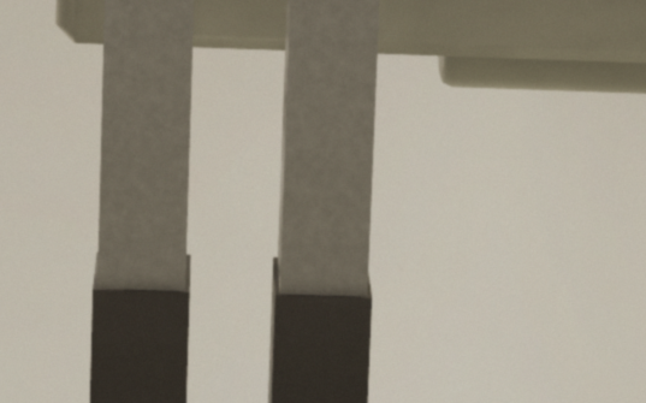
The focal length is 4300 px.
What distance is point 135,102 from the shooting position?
7.198 feet

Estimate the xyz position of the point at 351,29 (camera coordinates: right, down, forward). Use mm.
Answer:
(15, -87, 2188)

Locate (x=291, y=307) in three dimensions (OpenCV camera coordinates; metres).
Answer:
(-0.016, 0.055, 2.218)

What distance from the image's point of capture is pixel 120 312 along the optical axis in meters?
2.217

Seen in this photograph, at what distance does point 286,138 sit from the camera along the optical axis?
7.218 ft

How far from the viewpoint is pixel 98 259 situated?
7.466 ft

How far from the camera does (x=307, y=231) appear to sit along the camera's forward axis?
2212 millimetres

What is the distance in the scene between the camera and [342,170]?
2205 millimetres

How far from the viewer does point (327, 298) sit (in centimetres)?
221.8

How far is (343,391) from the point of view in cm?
223.0

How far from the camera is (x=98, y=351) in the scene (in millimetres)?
2222

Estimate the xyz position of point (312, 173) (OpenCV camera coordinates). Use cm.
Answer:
(-0.6, -1.4, 220.5)
